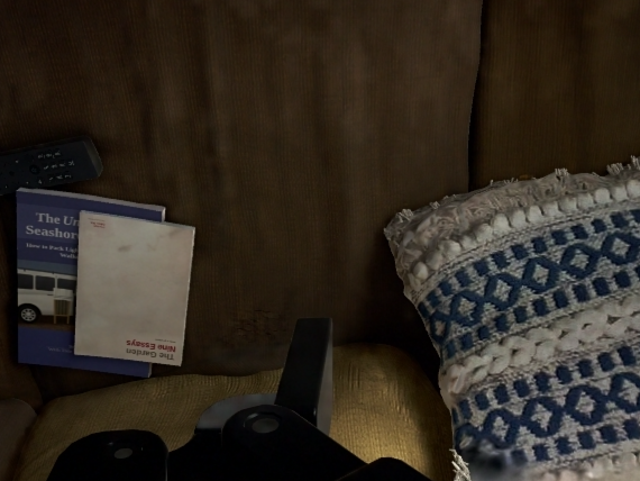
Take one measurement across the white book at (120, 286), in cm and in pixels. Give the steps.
Actual size ~ 12.4 cm
Edge pixels: (77, 282), (188, 293)
Size in pixels = sqrt((188 - 77)**2 + (293 - 282)**2) = 112 px
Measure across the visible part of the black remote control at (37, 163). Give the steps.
Actual size ~ 4.7 cm
Edge pixels: (34, 145), (41, 187)
Size in pixels = sqrt((41 - 34)**2 + (187 - 145)**2) = 43 px
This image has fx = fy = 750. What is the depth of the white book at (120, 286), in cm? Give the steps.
Distance from the camera = focal length * actual size / size in pixels = 750 * 12.4 / 112 = 83.0 cm
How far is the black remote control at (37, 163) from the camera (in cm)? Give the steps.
Distance from the camera = focal length * actual size / size in pixels = 750 * 4.7 / 43 = 82.0 cm
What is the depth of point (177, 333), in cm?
88.9
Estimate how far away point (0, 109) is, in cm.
79.0
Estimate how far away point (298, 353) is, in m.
0.133
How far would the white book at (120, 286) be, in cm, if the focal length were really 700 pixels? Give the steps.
Distance from the camera = focal length * actual size / size in pixels = 700 * 12.4 / 112 = 77.5 cm
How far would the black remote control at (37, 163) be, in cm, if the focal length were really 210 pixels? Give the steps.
Distance from the camera = focal length * actual size / size in pixels = 210 * 4.7 / 43 = 23.0 cm
